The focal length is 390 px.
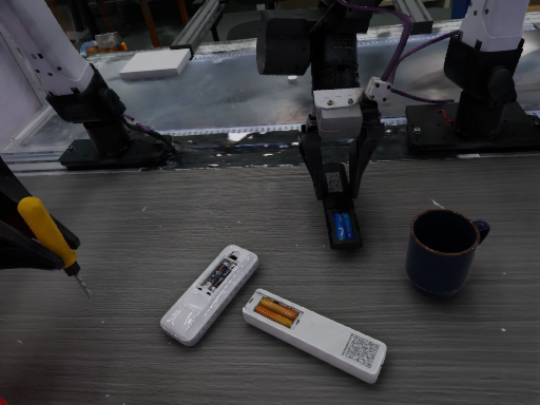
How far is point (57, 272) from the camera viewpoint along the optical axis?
0.527m

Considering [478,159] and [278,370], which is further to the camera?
[478,159]

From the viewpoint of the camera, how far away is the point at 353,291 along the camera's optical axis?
0.445 meters

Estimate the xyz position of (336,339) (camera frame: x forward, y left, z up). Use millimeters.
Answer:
(382, -66, -134)

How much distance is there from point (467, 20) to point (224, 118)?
0.450 m

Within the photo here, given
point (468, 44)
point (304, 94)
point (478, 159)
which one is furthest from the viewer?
point (304, 94)

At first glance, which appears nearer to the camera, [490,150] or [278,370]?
[278,370]

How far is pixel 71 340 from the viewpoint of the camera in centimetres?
44.5

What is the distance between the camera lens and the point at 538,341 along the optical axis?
1.235ft

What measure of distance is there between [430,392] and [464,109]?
0.405 metres

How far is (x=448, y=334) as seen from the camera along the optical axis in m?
0.393

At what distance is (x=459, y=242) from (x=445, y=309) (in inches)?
2.89

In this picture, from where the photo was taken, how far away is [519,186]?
535mm

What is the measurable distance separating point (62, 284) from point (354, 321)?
14.73 inches

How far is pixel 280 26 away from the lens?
0.434 meters

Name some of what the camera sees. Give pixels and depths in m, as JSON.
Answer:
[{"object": "dark blue mug", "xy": [435, 255], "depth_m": 0.372}, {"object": "black remote control", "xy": [336, 184], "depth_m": 0.535}, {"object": "dark battery", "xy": [206, 285], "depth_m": 0.452}, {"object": "white board", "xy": [159, 68], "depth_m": 0.966}, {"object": "yellow screwdriver", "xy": [40, 216], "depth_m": 0.303}, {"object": "white remote control", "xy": [191, 320], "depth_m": 0.420}]

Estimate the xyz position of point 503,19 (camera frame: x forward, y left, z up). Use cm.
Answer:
(47.3, -28.3, 22.2)

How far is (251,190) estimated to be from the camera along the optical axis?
60.4cm
